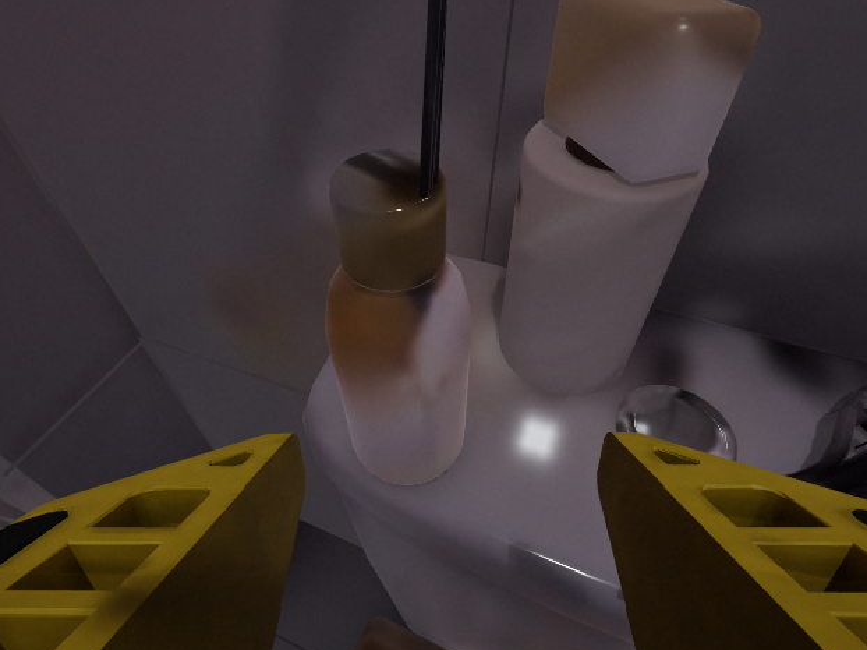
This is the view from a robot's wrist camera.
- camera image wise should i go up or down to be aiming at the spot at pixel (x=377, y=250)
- Up.
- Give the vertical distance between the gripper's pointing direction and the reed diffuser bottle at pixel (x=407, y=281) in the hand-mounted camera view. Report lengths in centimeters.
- 0.8 cm up.
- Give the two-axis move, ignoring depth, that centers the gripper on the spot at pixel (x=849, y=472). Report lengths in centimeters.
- 15.9 cm to the right and 8.2 cm down.
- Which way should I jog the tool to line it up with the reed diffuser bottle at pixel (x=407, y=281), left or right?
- Left.
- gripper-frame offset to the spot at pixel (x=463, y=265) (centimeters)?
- 1.2 cm to the right, 6.1 cm down and 21.8 cm forward.
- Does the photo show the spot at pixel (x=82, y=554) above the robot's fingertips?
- No.
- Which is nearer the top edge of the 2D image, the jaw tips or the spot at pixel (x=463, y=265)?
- The spot at pixel (x=463, y=265).
